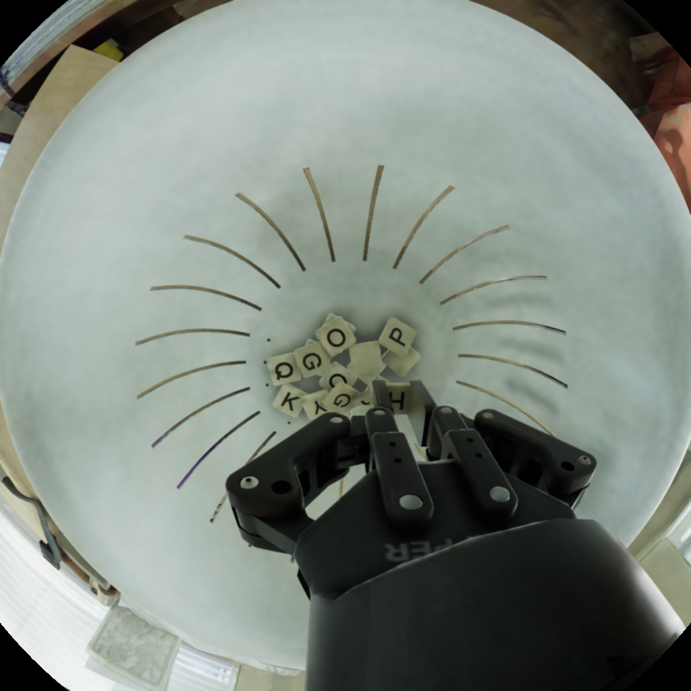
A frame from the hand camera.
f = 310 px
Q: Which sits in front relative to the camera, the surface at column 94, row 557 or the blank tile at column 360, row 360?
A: The surface at column 94, row 557.
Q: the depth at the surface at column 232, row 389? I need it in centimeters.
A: About 19.3 cm.
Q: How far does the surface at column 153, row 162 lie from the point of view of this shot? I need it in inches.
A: About 2.3 in.
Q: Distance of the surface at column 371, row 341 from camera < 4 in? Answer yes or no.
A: No.
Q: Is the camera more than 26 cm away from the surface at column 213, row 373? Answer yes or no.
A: No.
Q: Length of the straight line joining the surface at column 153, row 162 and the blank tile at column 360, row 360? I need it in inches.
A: About 6.0 in.
